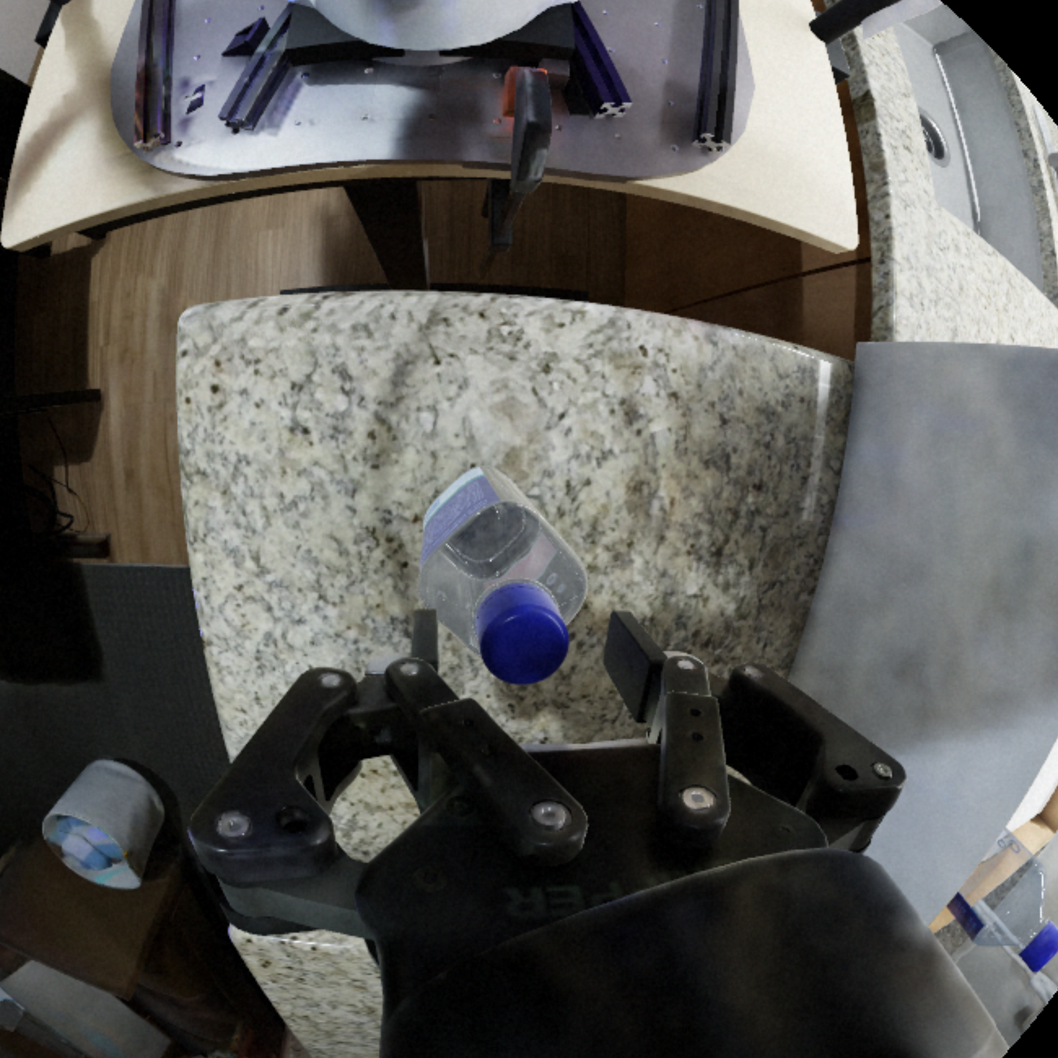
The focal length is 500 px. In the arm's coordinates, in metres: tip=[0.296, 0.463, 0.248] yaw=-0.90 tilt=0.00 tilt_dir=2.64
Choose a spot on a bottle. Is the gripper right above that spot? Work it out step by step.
Bottle: at (454, 578)
Going straight down, the gripper lands at: (480, 517)
Offset right in the picture ≈ -0.021 m
Offset up in the picture ≈ 0.007 m (measured in the arm's xy plane; from this camera angle, the point appears below the landing spot)
Picture right, in the arm's axes = (cos(yaw), sin(yaw)) = (cos(-0.90), sin(-0.90)) = (0.622, -0.783)
Picture up, in the arm's axes = (-sin(yaw), cos(yaw)) = (0.783, 0.622)
Move = offset right × picture right + offset up × picture up = -0.021 × (0.622, -0.783) + 0.007 × (0.783, 0.622) = (-0.008, 0.021) m
Goal = tip + move = (0.296, 0.463) + (-0.008, 0.021) = (0.288, 0.484) m
Distance to move = √((-0.008)² + 0.021²) = 0.022 m
Lined up (within 0.02 m)? 0.022 ≥ 0.02, so no
